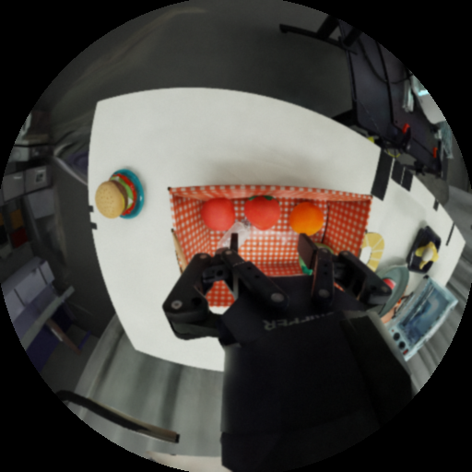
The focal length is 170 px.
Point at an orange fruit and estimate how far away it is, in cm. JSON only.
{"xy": [301, 218], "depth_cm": 23.0}
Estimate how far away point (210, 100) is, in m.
0.21
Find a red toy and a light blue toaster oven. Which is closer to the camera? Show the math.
Red toy: pixel (256, 211), depth ~ 21.6 cm
Light blue toaster oven: pixel (397, 331), depth ~ 38.8 cm
Compare the depths: 21.6 < 38.8
Closer: red toy
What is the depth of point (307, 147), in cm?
23.4
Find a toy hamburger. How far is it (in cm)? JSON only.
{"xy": [120, 188], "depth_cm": 22.1}
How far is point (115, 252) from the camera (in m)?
0.33
